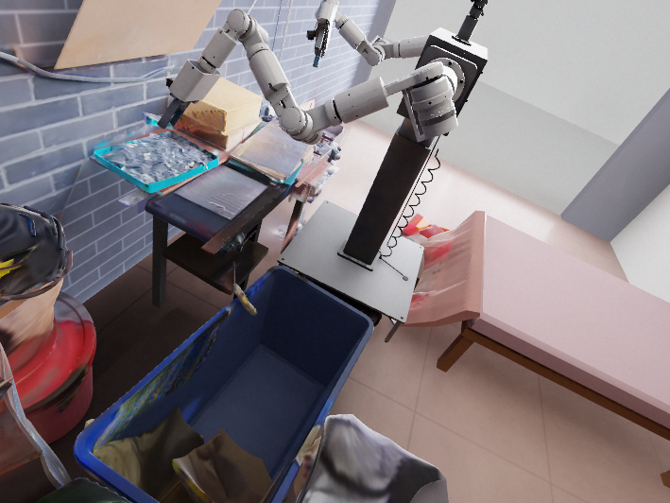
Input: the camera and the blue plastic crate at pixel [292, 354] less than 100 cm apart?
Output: no
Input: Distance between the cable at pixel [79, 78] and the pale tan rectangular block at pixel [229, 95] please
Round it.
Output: about 51 cm
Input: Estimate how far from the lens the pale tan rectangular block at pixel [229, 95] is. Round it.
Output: about 139 cm
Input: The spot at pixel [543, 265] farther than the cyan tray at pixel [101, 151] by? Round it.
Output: about 80 cm
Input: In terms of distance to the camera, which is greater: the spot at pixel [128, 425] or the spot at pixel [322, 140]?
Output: the spot at pixel [322, 140]
